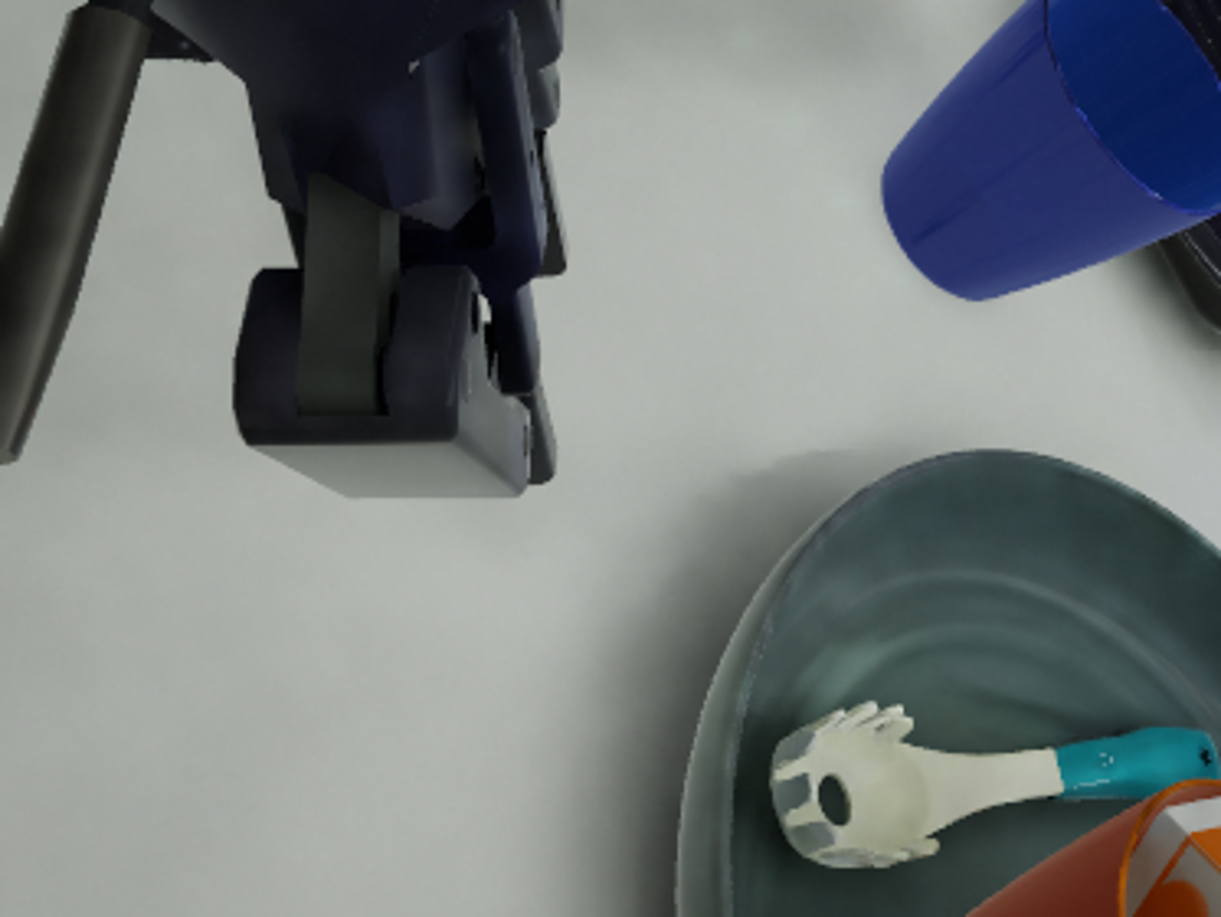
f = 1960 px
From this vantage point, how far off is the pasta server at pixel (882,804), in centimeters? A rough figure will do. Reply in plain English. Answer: Maybe 45 cm.
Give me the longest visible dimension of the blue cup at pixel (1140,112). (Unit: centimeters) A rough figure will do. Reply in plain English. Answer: Probably 10 cm.
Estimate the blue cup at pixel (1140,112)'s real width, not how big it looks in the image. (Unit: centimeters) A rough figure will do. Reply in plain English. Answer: That'd be about 7 cm.
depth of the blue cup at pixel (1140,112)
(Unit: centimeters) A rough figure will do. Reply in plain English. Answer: I'd estimate 56 cm.
